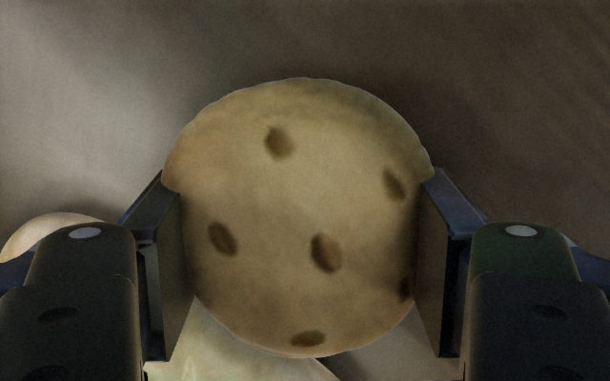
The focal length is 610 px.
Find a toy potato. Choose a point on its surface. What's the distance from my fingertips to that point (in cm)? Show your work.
Where the fingertips would meet: pixel (303, 214), depth ≈ 12.6 cm
Toy potato: pixel (288, 157), depth ≈ 9.8 cm
Ahead = object depth − fingertip depth = 9.8 − 12.6 = -2.8 cm
Right of the fingertips ≈ -0.2 cm
Down from the fingertips ≈ -1.0 cm
Straight-line distance = √(ahead² + right² + down²) = √((-2.8)² + (-0.2)² + (-1.0)²) = 3.0 cm
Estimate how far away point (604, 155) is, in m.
0.140
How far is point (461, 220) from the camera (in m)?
0.090
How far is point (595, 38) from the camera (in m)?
0.132
